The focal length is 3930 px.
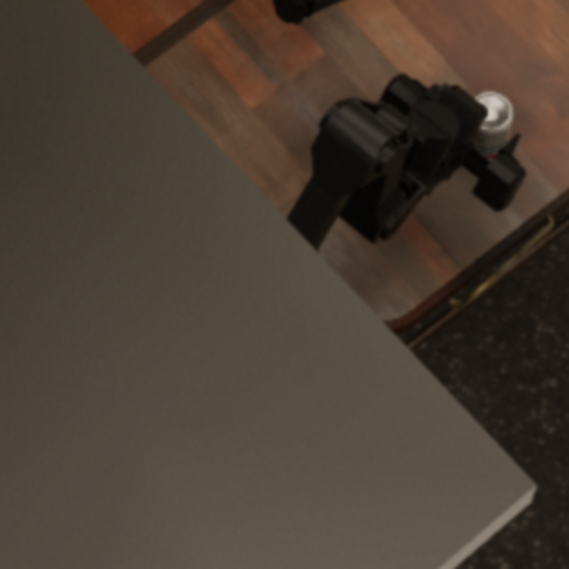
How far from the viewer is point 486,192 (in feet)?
14.466

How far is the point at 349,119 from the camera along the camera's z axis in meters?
4.045

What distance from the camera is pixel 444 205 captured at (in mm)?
4532

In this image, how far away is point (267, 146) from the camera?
14.934ft

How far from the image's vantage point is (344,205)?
14.063ft

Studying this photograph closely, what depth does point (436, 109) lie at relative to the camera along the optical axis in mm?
4302

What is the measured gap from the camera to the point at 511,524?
5.128 m

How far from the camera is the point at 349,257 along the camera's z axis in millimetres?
4507
